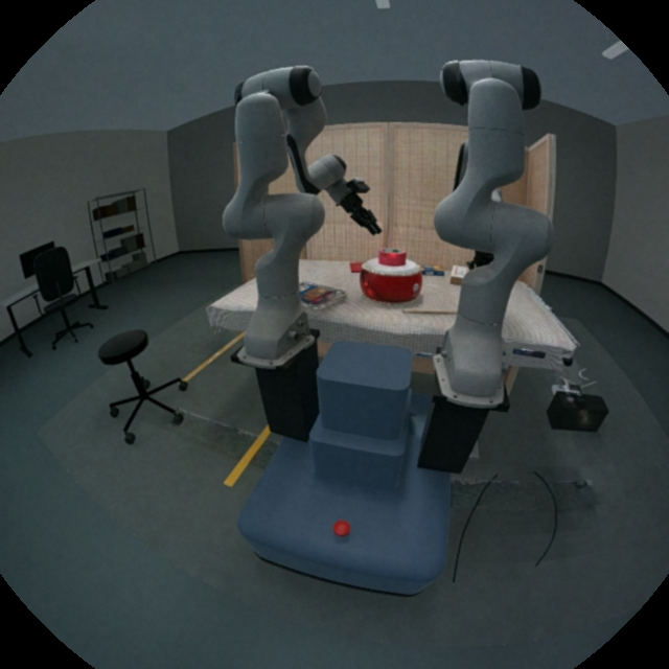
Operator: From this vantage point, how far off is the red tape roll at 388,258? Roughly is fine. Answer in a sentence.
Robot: From where the picture was taken, the red tape roll at 388,258 is about 38 inches away.
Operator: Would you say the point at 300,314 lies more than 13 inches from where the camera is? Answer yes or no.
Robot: Yes
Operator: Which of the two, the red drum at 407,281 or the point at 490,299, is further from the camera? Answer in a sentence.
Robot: Seen from the camera, of the red drum at 407,281 and the point at 490,299 the further one is the red drum at 407,281.
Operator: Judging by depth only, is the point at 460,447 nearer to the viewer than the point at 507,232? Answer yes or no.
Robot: No
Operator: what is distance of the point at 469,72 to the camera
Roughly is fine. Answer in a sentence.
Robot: The z-distance from the camera to the point at 469,72 is 13 inches.
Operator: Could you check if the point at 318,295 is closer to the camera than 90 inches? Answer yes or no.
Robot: Yes
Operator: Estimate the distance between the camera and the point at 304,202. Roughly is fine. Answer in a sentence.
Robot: In camera coordinates, the point at 304,202 has a depth of 23 inches.
